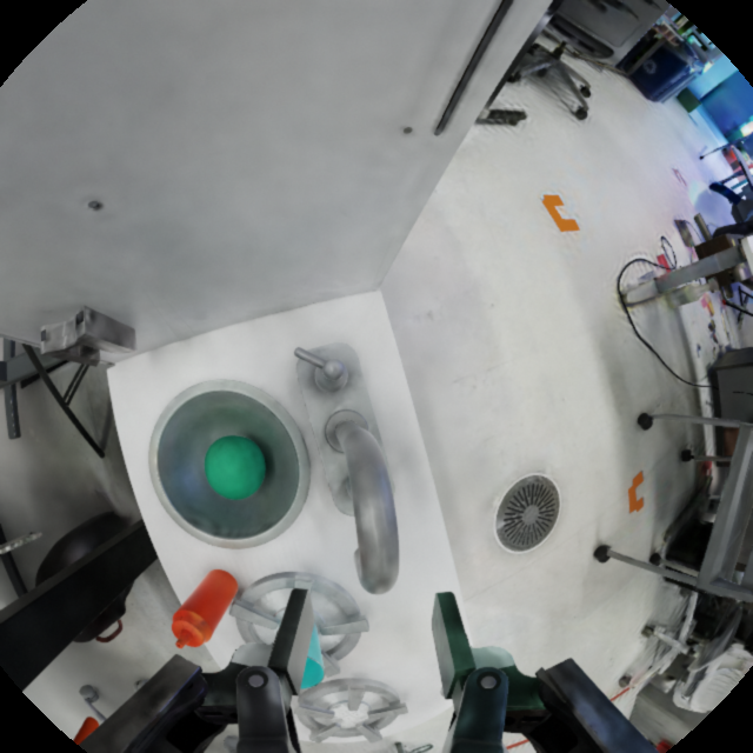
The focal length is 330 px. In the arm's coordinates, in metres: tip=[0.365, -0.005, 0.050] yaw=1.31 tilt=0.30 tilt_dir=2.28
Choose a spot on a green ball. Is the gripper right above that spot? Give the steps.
Green ball: pixel (242, 479)
Spot straight below the gripper: (361, 566)
Error right in the picture: about -0.093 m
Error up in the picture: about 0.007 m
Picture right, in the arm's axes = (cos(yaw), sin(yaw)) = (cos(1.31), sin(1.31)) = (0.258, 0.966)
Picture up, in the arm's axes = (-sin(yaw), cos(yaw)) = (-0.966, 0.258)
Move = error right * picture right + error up * picture up = -0.093 * (0.258, 0.966) + 0.007 * (-0.966, 0.258) = (-0.031, -0.088) m
New position = tip + move = (0.365, -0.005) + (-0.031, -0.088) = (0.334, -0.093) m
Length of the move = sqrt((-0.031)^2 + (-0.088)^2) = 0.093 m
Lined up (within 0.02 m)? 0.093 >= 0.02, so no
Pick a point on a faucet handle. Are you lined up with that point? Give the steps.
Faucet handle: pixel (325, 379)
Spot straight below the gripper: (361, 566)
Error right in the picture: about -0.014 m
Error up in the picture: about 0.100 m
Picture right, in the arm's axes = (cos(yaw), sin(yaw)) = (cos(1.31), sin(1.31)) = (0.258, 0.966)
Picture up, in the arm's axes = (-sin(yaw), cos(yaw)) = (-0.966, 0.258)
Move = error right * picture right + error up * picture up = -0.014 * (0.258, 0.966) + 0.100 * (-0.966, 0.258) = (-0.100, 0.012) m
New position = tip + move = (0.365, -0.005) + (-0.100, 0.012) = (0.265, 0.007) m
Length of the move = sqrt((-0.100)^2 + 0.012^2) = 0.101 m
Lined up (within 0.02 m)? 0.101 >= 0.02, so no
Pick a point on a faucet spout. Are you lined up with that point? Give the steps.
Faucet spout: pixel (367, 515)
Spot straight below the gripper: (361, 566)
Error right in the picture: about 0.002 m
Error up in the picture: about 0.030 m
Picture right, in the arm's axes = (cos(yaw), sin(yaw)) = (cos(1.31), sin(1.31)) = (0.258, 0.966)
Picture up, in the arm's axes = (-sin(yaw), cos(yaw)) = (-0.966, 0.258)
Move = error right * picture right + error up * picture up = 0.002 * (0.258, 0.966) + 0.030 * (-0.966, 0.258) = (-0.028, 0.010) m
New position = tip + move = (0.365, -0.005) + (-0.028, 0.010) = (0.337, 0.005) m
Length of the move = sqrt((-0.028)^2 + 0.010^2) = 0.030 m
Lined up (within 0.02 m)? 0.030 >= 0.02, so no
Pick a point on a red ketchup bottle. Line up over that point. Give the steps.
Red ketchup bottle: pixel (204, 599)
Spot straight below the gripper: (361, 566)
Error right in the picture: about -0.122 m
Error up in the picture: about -0.089 m
Picture right, in the arm's axes = (cos(yaw), sin(yaw)) = (cos(1.31), sin(1.31)) = (0.258, 0.966)
Picture up, in the arm's axes = (-sin(yaw), cos(yaw)) = (-0.966, 0.258)
Move = error right * picture right + error up * picture up = -0.122 * (0.258, 0.966) + (-0.089) * (-0.966, 0.258) = (0.054, -0.141) m
New position = tip + move = (0.365, -0.005) + (0.054, -0.141) = (0.419, -0.146) m
Length of the move = sqrt(0.054^2 + (-0.141)^2) = 0.151 m
Lined up to begin with (within 0.02 m)? 0.151 >= 0.02, so no
